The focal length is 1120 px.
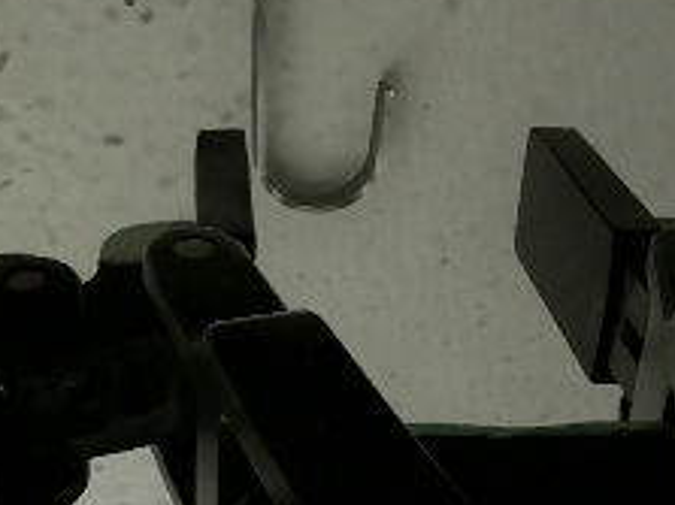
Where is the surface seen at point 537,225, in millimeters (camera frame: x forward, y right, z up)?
(167, 29, 4)

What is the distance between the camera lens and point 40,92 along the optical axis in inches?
7.97

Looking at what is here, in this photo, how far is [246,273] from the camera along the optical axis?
0.12 metres

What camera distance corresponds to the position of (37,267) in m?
0.12

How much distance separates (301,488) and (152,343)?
0.136 ft

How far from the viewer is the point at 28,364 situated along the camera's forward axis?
0.12 metres

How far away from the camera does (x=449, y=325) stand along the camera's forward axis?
9.42 inches

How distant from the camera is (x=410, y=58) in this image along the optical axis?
0.685 ft

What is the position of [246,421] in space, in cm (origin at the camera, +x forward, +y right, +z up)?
(9.2, -0.8, -1.4)

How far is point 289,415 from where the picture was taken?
9.0 centimetres

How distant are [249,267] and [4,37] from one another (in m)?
0.10

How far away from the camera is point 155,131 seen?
0.21 meters

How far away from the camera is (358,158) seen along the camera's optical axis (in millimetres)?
218

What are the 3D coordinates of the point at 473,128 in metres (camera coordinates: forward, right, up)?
(0.218, 0.026, 0.024)
